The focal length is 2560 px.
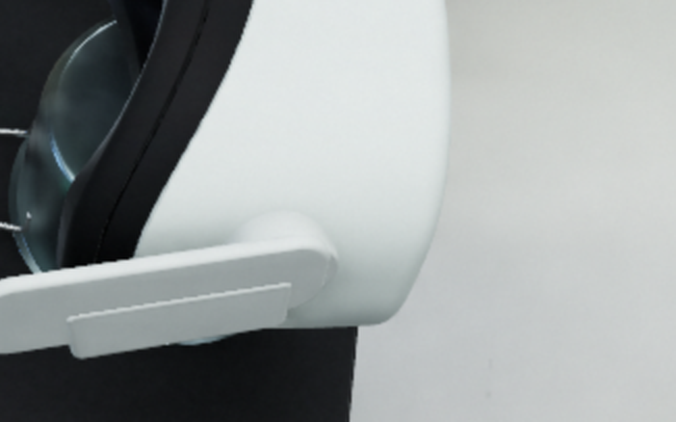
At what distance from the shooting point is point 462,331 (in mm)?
1595

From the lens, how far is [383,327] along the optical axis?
1585 millimetres

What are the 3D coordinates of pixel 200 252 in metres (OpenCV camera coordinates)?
(-0.032, 0.010, 0.605)

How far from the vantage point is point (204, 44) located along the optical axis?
616 mm

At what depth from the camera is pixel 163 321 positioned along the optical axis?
62.3 centimetres

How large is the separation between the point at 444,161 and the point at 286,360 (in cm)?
15.3

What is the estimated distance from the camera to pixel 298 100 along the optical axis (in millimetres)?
615

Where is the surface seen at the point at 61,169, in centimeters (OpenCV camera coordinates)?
(-7.8, -1.2, 72.1)

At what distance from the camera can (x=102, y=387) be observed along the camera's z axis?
746 mm

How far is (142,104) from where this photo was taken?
0.61 metres

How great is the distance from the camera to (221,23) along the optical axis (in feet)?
2.03

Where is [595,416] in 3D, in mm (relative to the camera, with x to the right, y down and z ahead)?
(157, 126, 1584)

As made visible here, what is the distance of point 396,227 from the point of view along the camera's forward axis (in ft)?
2.05
